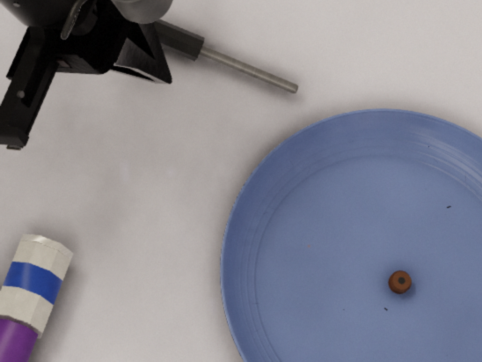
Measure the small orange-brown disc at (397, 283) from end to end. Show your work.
Actual span ≈ 1.3 cm
Opposite edges: (391, 290), (408, 273)
Span in the image = sqrt((408 - 391)^2 + (290 - 273)^2) = 24 px
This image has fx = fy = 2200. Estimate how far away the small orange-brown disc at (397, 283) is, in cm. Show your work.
Depth = focal length * actual span / span in the image = 2200 * 1.3 / 24 = 119.2 cm
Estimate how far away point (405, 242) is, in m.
1.206
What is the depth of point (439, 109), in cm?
124.2
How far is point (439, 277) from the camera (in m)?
1.203
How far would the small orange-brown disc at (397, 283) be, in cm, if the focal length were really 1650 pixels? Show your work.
Depth = focal length * actual span / span in the image = 1650 * 1.3 / 24 = 89.4 cm
